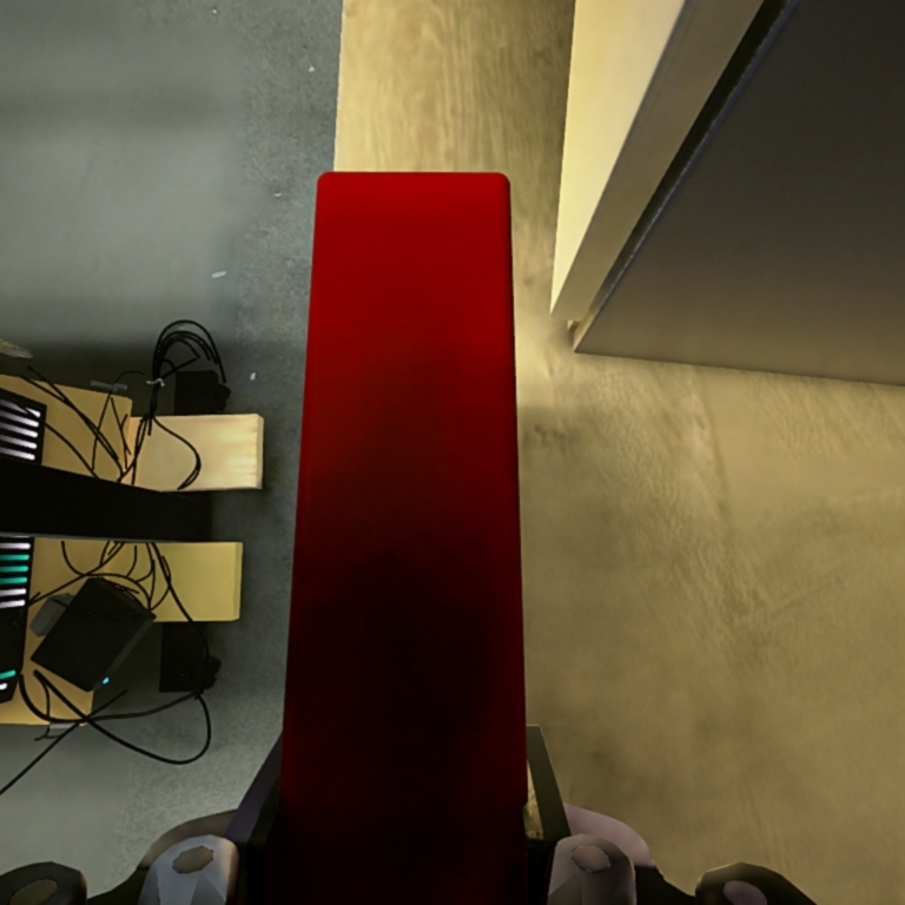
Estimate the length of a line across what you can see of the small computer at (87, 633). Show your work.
True size ≈ 12.4 cm
Edge pixels: (61, 614), (122, 659)
Apparent size = √((122 − 61)² + (659 − 614)²) = 76 px
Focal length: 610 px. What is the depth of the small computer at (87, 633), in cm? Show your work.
Depth = focal length × true size / apparent size = 610 × 12.4 / 76 = 99.5 cm
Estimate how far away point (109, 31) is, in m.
1.374
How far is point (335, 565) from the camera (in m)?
0.108
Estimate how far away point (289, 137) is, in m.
1.332
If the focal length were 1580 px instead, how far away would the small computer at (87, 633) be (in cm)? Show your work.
Depth = focal length × true size / apparent size = 1580 × 12.4 / 76 = 257.8 cm
